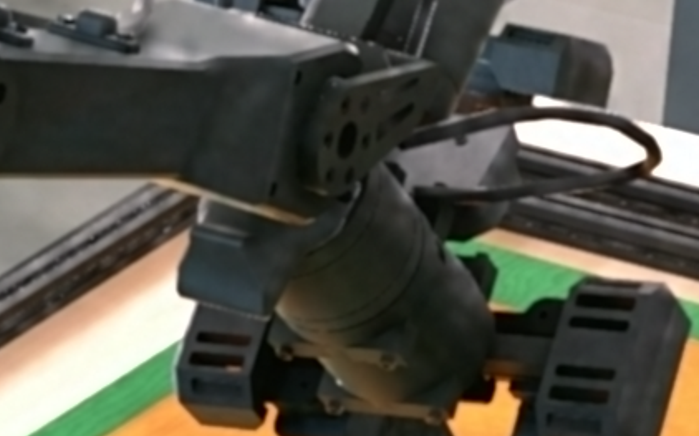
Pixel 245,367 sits 1.3 metres from the camera.
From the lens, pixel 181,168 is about 1.1 metres away.
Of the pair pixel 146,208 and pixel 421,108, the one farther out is pixel 146,208.
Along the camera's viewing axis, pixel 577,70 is 1.6 metres out.
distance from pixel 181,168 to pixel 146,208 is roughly 0.9 metres
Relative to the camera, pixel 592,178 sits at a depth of 1.3 metres.
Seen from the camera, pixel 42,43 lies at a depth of 1.1 metres.
